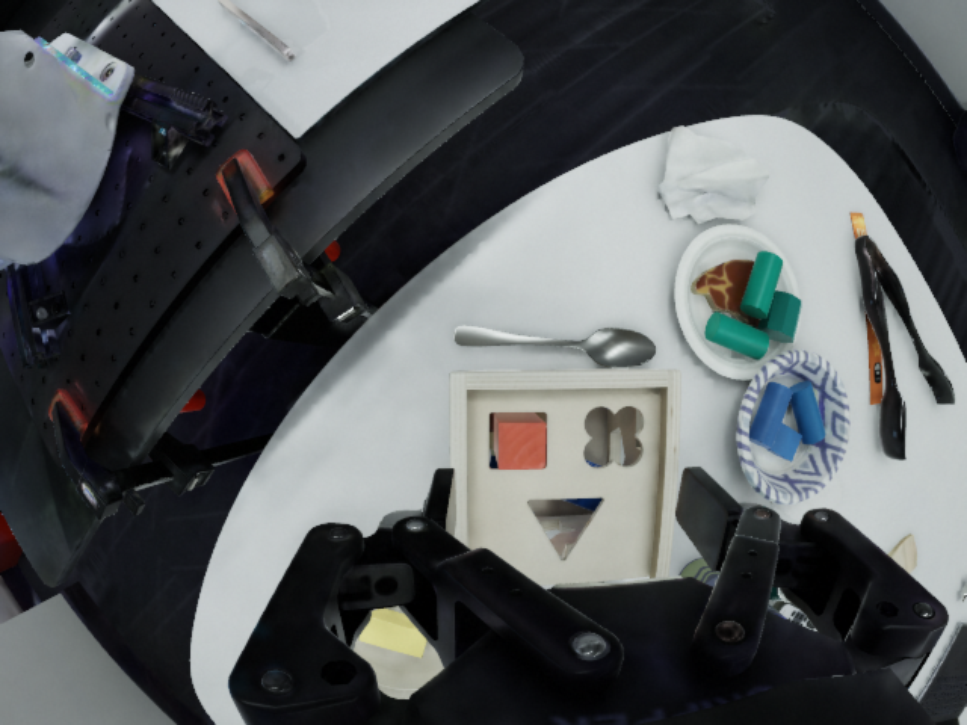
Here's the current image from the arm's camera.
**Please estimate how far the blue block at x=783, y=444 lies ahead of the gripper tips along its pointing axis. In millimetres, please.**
214 mm.

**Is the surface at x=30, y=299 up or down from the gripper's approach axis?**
Up.

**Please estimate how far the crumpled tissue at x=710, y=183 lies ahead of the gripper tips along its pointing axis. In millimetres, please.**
250 mm.

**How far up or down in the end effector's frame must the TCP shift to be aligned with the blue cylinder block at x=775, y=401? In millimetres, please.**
Down: 34 mm.

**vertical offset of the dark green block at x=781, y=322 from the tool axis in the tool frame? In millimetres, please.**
Up: 41 mm.

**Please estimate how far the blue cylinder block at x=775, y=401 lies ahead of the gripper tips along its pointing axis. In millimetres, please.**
214 mm.

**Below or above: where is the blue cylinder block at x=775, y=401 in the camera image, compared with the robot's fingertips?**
Above.

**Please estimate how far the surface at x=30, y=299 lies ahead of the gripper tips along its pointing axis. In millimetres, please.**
71 mm.

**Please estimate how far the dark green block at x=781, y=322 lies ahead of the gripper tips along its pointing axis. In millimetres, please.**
218 mm.

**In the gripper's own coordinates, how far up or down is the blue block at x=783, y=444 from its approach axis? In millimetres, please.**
Down: 79 mm.

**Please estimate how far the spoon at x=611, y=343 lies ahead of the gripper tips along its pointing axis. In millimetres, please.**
246 mm.

